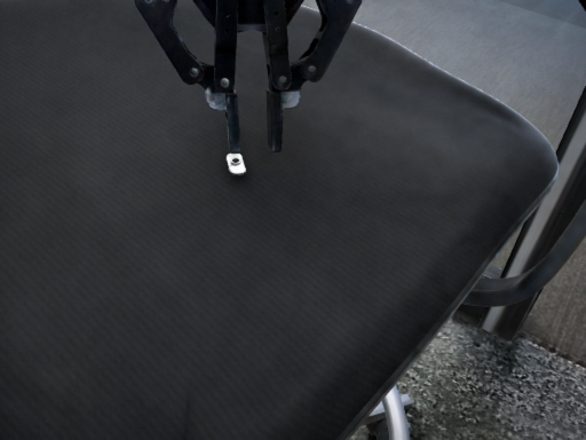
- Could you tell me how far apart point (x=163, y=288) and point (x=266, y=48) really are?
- Approximately 6.3 inches.
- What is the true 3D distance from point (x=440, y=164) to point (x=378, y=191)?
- Approximately 2.3 inches.
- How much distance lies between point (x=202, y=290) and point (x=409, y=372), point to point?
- Approximately 37.9 inches.
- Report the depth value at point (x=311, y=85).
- Approximately 20.7 inches.
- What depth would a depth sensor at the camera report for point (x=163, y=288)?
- Approximately 13.7 inches.
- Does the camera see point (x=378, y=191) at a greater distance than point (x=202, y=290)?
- Yes.
